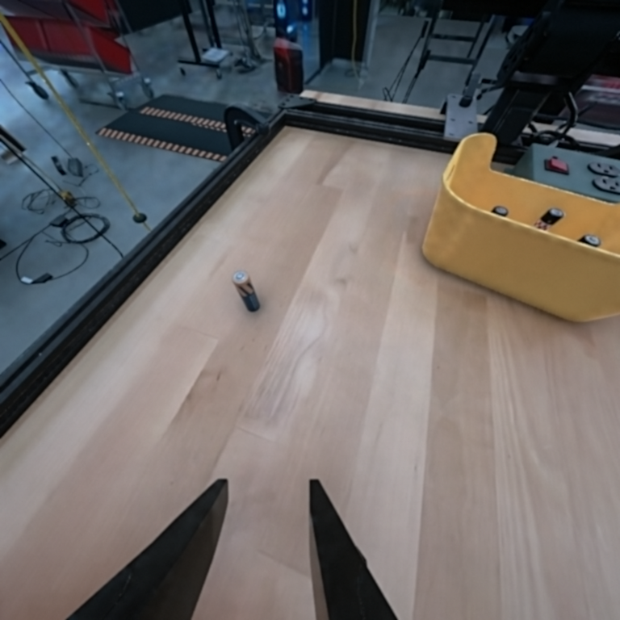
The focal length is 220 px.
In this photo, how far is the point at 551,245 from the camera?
16.1 cm

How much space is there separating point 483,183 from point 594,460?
281 mm

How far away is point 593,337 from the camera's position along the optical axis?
20.3 centimetres

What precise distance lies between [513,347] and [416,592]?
0.638 feet

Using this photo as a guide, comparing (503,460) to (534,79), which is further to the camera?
(534,79)

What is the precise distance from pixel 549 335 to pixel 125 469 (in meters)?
0.373

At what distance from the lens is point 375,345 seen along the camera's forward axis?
7.81 inches

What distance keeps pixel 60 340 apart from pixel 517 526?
0.363m

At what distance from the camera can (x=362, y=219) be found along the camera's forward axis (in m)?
0.282

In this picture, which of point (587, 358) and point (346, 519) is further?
point (587, 358)

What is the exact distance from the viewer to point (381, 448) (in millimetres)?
160

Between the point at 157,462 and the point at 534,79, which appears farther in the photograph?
the point at 534,79

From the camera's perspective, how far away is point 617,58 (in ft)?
1.645

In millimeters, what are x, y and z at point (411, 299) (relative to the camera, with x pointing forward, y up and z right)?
(223, 11, 105)

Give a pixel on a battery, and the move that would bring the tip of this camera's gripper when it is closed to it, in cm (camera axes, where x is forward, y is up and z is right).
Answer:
[551, 217], offset (12.3, 16.5, 25.4)

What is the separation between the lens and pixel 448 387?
181 mm

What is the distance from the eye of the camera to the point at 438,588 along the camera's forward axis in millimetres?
126

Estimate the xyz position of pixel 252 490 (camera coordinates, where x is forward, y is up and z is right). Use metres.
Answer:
(0.148, -0.124, -0.040)
